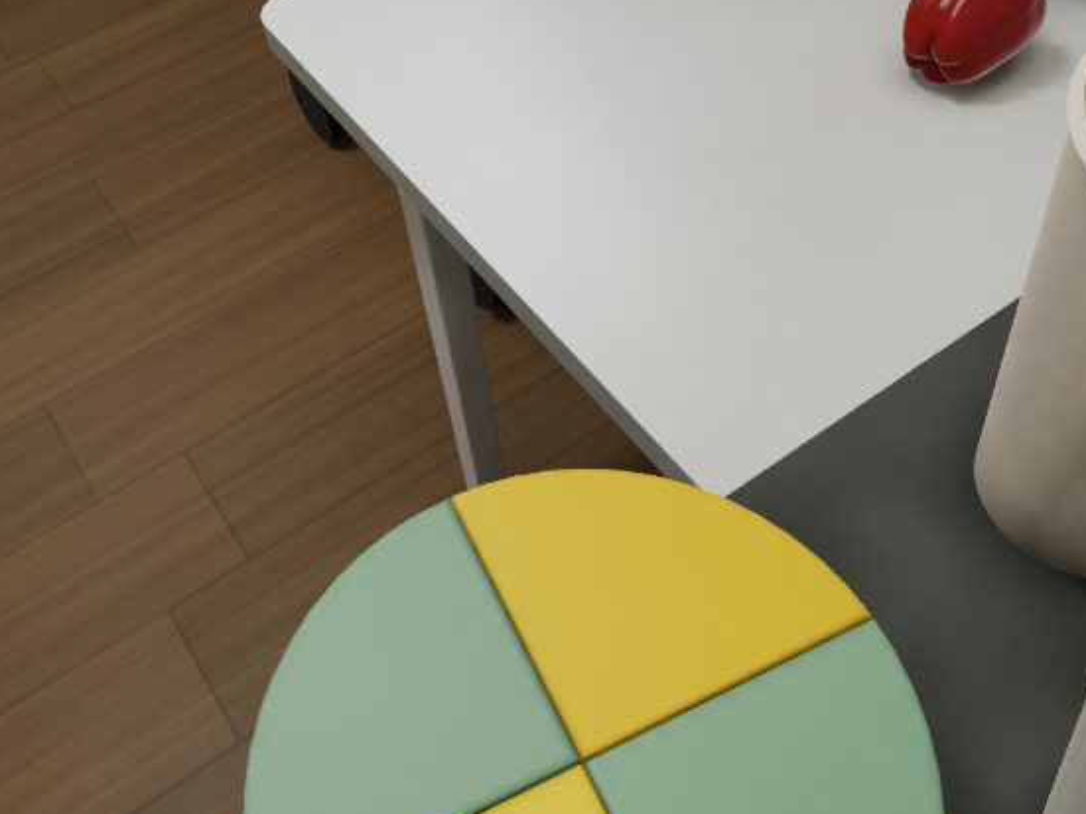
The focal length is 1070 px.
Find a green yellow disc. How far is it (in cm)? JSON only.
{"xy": [462, 718], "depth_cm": 13.4}
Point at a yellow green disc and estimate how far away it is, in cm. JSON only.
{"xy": [635, 611], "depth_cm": 14.0}
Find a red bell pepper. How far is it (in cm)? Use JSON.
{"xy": [978, 2], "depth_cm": 64.3}
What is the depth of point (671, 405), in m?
0.569
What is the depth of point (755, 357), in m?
0.582
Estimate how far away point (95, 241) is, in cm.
177.9
